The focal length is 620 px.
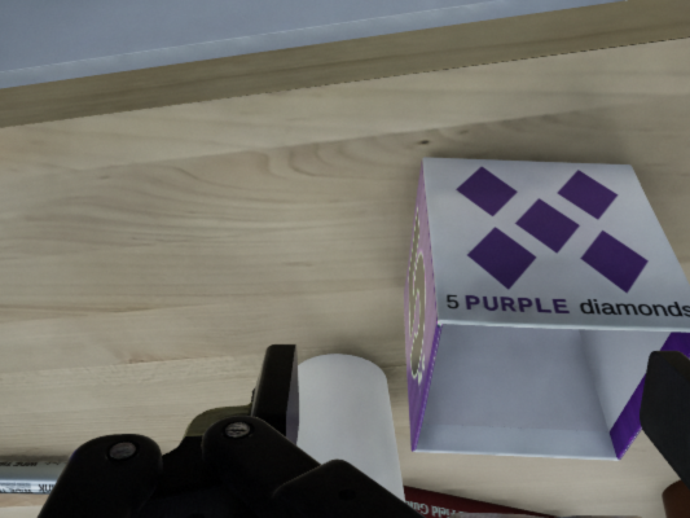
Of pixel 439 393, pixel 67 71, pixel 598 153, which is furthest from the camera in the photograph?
pixel 67 71

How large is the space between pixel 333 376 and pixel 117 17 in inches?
8.09

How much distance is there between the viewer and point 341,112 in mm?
227

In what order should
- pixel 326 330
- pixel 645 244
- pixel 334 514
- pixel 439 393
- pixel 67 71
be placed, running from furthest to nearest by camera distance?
pixel 326 330 > pixel 67 71 > pixel 439 393 > pixel 645 244 > pixel 334 514

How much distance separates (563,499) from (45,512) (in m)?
0.435

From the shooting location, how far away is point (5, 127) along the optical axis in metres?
0.237

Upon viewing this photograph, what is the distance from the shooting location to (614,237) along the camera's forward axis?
0.684 feet

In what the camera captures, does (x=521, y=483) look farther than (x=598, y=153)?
Yes

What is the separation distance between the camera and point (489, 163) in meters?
0.237

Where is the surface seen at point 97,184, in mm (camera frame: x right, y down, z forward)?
(-101, -30, 255)

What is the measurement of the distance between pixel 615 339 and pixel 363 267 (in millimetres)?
110

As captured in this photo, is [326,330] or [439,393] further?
[326,330]

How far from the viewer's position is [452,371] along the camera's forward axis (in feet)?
0.865

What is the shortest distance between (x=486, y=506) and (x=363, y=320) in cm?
22.3

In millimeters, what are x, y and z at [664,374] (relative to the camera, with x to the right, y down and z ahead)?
(75, 27, 145)

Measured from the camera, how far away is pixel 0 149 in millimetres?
245

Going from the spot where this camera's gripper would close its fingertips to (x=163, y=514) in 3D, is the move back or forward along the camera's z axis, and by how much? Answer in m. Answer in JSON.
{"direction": "back", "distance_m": 0.065}

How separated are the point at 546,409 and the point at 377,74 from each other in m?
0.147

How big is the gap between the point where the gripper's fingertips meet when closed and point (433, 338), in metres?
0.023

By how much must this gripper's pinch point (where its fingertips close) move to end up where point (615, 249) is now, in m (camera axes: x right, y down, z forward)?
(0.058, -0.030, 0.037)

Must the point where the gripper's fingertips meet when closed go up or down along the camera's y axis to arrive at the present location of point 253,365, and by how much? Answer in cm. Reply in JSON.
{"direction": "down", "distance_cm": 3.1}

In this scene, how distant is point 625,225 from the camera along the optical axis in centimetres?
21.3

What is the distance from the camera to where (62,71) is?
0.278m

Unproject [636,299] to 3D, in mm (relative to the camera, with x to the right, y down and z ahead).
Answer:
(89, 12, 189)

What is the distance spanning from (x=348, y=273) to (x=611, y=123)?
0.416 feet

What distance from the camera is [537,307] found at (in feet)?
0.612

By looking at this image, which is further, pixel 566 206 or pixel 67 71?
pixel 67 71
